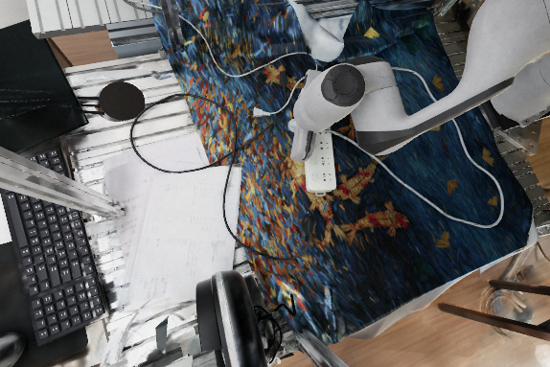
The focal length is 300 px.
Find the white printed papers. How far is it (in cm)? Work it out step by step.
Location: (169, 224)
Edges: (166, 172), (187, 300)
Apparent size = sqrt((187 - 166)**2 + (300 - 172)**2) = 130 px
Actual size ~ 28.8 cm
Depth = focal length * actual size / apparent size = 300 * 28.8 / 130 = 66.5 cm
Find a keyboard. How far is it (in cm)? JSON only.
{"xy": [48, 270], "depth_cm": 60.7}
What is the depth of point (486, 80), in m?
0.435
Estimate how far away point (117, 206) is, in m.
0.642
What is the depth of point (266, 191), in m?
0.744
